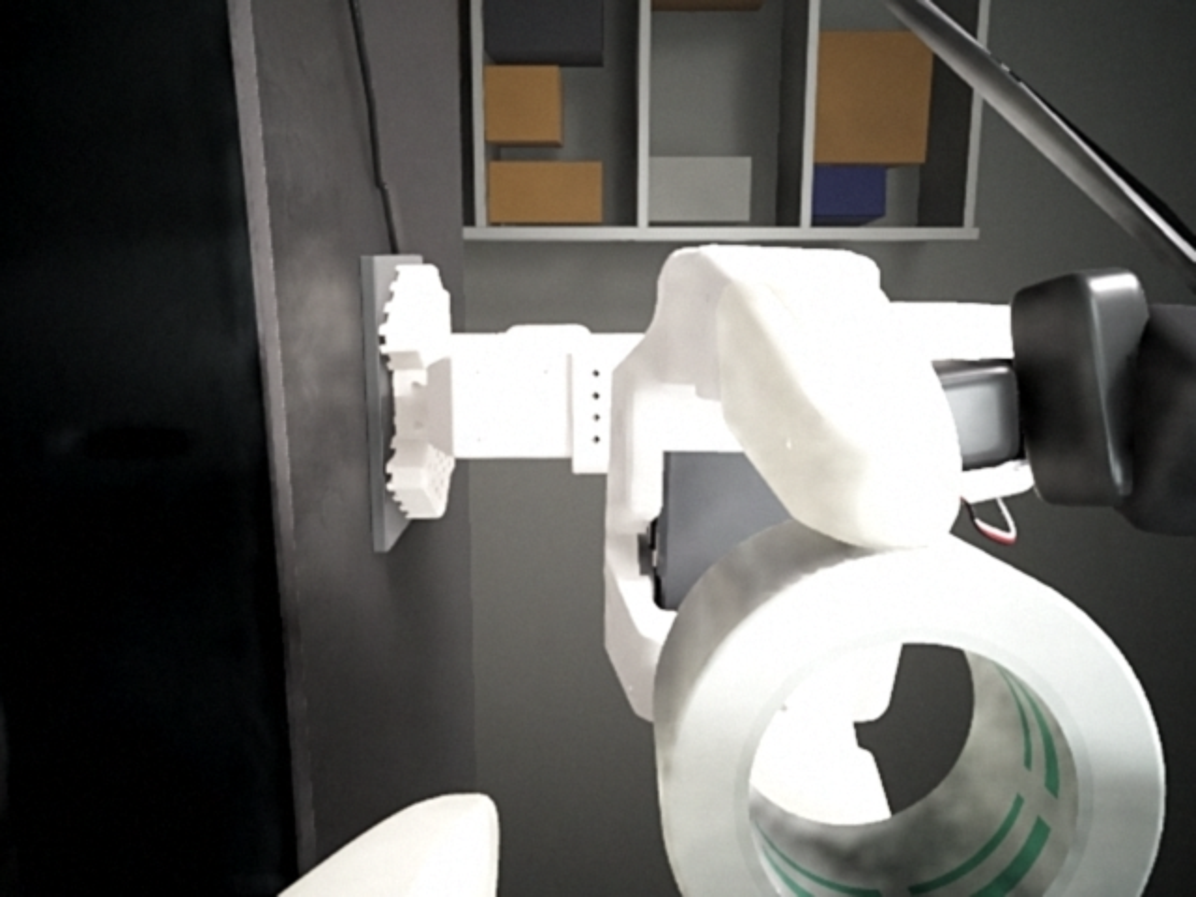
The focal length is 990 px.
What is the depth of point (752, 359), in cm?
10.3
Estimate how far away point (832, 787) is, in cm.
11.7
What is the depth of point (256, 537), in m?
0.15
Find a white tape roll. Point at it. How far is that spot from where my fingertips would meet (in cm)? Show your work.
Where the fingertips would meet: at (674, 825), depth ≈ 8.7 cm
White tape roll: at (1082, 808), depth ≈ 7.9 cm
Forward = object depth - fingertip depth = 7.9 - 8.7 = -0.8 cm
Right of the fingertips ≈ 3.2 cm
Down from the fingertips ≈ -0.5 cm
Total distance = sqrt(forward^2 + right^2 + down^2) = sqrt((-0.8)^2 + 3.2^2 + (-0.5)^2) = 3.3 cm
